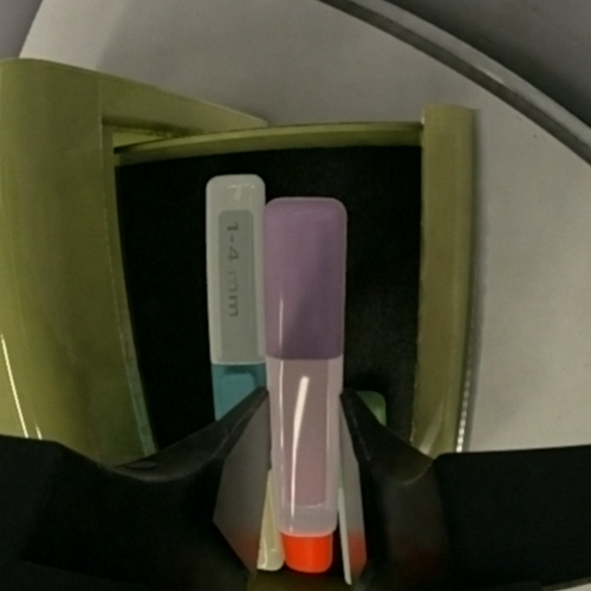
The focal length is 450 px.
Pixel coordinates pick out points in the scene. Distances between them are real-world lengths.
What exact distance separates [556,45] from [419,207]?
0.164 metres

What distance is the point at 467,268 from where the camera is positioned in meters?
0.118

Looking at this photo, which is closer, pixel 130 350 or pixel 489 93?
pixel 130 350

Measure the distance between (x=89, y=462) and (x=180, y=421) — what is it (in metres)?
0.195

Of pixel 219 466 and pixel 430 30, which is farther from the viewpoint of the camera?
pixel 430 30

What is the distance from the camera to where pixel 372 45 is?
0.232 m

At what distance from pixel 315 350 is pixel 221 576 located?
67 mm

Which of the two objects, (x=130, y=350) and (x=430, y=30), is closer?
(x=130, y=350)

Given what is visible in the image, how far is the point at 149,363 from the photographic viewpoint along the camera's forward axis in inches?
8.63

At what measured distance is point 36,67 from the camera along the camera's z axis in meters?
0.090

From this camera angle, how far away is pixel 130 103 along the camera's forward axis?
0.427 feet

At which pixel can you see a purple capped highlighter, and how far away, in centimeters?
(310,506), 14.4 centimeters

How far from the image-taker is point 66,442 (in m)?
0.110

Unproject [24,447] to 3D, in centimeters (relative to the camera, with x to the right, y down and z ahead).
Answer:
(-2.5, 1.3, 3.5)

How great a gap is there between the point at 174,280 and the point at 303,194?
72 mm

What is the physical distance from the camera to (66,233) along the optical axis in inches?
4.27

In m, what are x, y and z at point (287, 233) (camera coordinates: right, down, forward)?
(-0.002, -0.017, 0.120)

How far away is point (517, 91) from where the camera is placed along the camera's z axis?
0.227 m
